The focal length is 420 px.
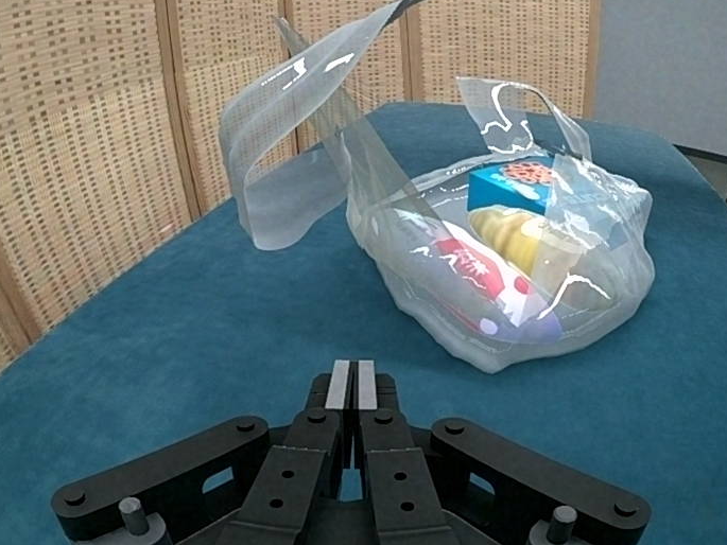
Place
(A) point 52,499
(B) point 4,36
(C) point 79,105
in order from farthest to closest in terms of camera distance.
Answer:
1. (C) point 79,105
2. (B) point 4,36
3. (A) point 52,499

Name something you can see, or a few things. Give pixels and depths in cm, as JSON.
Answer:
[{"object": "clear plastic bag", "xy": [594, 259], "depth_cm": 27.3}]

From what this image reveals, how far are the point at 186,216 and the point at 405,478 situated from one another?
3.041 feet

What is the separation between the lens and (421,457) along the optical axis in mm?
83

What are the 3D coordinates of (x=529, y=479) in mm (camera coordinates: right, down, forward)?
(35, 45, 79)

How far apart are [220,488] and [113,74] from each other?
77.7cm

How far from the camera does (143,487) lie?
2.91 inches

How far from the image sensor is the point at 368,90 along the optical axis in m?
1.30

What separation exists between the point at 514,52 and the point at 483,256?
1.30 metres

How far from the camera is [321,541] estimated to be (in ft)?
0.22

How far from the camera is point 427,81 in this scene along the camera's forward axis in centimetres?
133.3

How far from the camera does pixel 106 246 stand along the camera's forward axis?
69.3 cm

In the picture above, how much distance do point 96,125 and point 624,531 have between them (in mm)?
819

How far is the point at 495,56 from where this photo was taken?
1.27 meters

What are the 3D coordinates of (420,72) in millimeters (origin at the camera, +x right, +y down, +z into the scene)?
(195, -678, 1314)

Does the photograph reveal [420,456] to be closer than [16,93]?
Yes

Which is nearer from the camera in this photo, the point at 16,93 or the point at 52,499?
the point at 52,499

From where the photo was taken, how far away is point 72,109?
55.6cm
